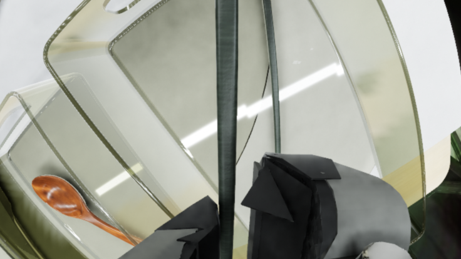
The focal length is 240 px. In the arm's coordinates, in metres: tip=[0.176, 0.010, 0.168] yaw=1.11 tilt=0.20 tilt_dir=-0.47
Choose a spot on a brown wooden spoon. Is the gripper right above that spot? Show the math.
Brown wooden spoon: at (44, 186)
Where the gripper would land: (223, 122)
Error right in the picture ≈ -0.186 m
Error up in the picture ≈ -0.058 m
Picture right, in the arm's axes = (cos(yaw), sin(yaw)) = (cos(1.11), sin(1.11)) = (0.445, 0.896)
Picture up, in the arm's axes = (-sin(yaw), cos(yaw)) = (-0.896, 0.445)
Move = error right * picture right + error up * picture up = -0.186 * (0.445, 0.896) + (-0.058) * (-0.896, 0.445) = (-0.031, -0.192) m
New position = tip + move = (0.176, 0.010) + (-0.031, -0.192) = (0.145, -0.182) m
Distance to move = sqrt((-0.031)^2 + (-0.192)^2) = 0.194 m
Lined up (within 0.02 m)? 0.194 >= 0.02, so no
